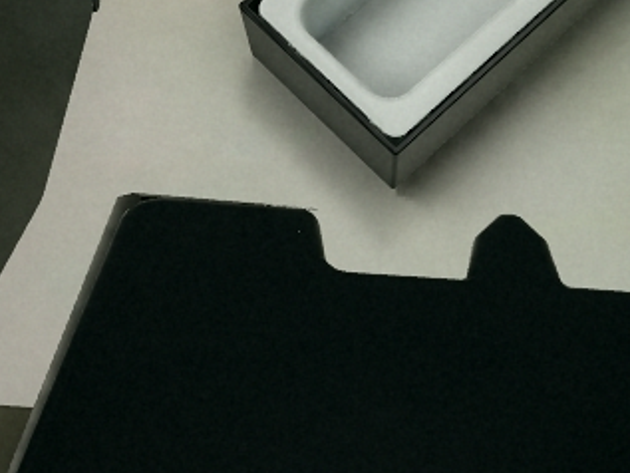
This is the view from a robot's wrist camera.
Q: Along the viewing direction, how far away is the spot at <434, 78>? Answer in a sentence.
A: Measured from the camera, the spot at <434, 78> is 17.3 cm away.
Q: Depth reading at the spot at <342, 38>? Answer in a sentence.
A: The range from the camera to the spot at <342, 38> is 19.6 cm.
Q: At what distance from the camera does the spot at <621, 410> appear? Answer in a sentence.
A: Seen from the camera, the spot at <621, 410> lies at a depth of 2.9 cm.
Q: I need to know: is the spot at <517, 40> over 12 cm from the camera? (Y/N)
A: Y
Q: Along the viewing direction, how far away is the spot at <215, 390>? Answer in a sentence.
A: The distance between the lens and the spot at <215, 390> is 3.0 cm.
